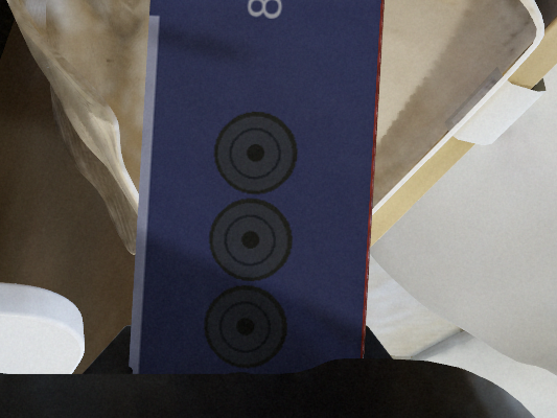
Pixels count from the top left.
**closest to cam between the surface at [503, 224] and the surface at [206, 213]?**
For the surface at [503, 224] versus the surface at [206, 213], closer to the camera is the surface at [206, 213].

**distance from camera to the surface at [339, 98]?**
The surface at [339, 98] has a depth from the camera of 13 centimetres.

**From the surface at [533, 70], how far is the surface at [206, 213]?**
Going straight from the surface at [533, 70] to the surface at [206, 213] covers 20 centimetres.

